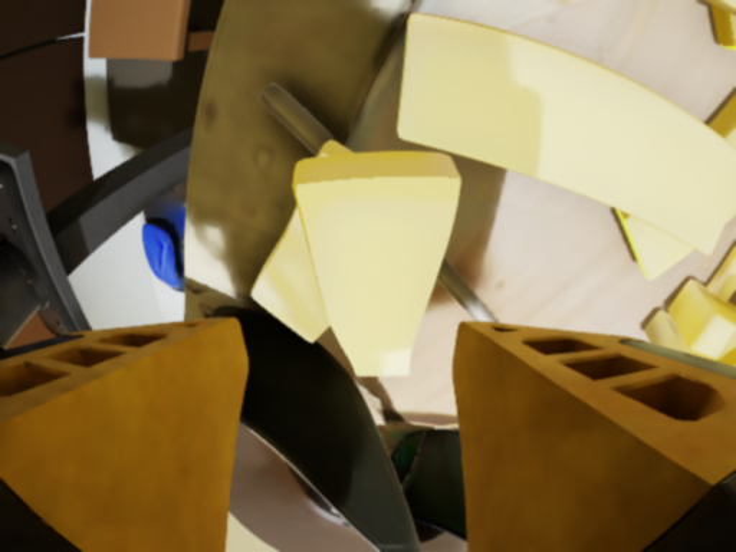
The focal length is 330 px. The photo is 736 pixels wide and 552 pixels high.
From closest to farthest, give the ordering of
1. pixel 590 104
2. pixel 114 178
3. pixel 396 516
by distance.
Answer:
pixel 590 104 < pixel 396 516 < pixel 114 178

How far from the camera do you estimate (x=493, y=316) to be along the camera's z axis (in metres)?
0.113

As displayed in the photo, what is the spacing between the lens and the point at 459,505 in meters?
0.141

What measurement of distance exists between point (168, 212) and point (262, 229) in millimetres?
960

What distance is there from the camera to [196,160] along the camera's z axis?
0.339 ft

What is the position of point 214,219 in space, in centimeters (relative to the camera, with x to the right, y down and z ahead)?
(-6.0, -2.2, 11.9)

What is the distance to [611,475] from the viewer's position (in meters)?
0.017

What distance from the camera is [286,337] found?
0.137 m

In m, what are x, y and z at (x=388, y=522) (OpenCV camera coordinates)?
(0.008, 0.096, 0.105)

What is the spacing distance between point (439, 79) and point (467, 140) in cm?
1.5

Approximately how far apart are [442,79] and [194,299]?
5.92 inches

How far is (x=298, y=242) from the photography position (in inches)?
3.81

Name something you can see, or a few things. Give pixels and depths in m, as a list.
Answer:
- silver metal rod (296, 115): 0.079 m
- foam strip (676, 180): 0.054 m
- pale yellow block (360, 259): 0.078 m

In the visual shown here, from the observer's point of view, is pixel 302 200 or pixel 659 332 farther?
pixel 659 332

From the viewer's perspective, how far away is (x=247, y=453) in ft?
0.582

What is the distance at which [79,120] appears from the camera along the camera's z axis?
2.289ft

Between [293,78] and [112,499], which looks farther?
[293,78]

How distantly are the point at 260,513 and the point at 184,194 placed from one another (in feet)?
2.860
